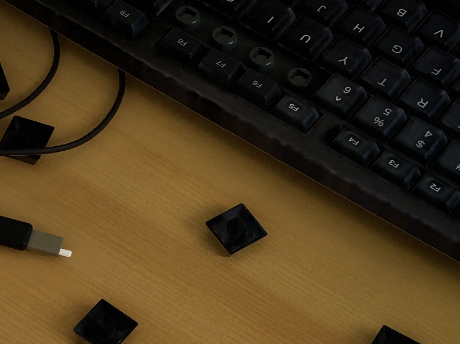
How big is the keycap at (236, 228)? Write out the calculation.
Physical size ≈ 1.8 cm
Edge pixels: (215, 240), (255, 219)
Size in pixels = √((255 - 215)² + (240 - 219)²) = 45 px
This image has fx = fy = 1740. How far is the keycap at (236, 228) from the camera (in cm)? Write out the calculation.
Distance = focal length · physical size / size in pixels = 1740 · 1.8 / 45 = 69.6 cm
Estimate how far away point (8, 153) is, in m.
0.698
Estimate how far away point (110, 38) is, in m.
0.725
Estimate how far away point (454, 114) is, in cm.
70.3
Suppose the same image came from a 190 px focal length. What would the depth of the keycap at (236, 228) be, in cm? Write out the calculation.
Distance = focal length · physical size / size in pixels = 190 · 1.8 / 45 = 7.6 cm
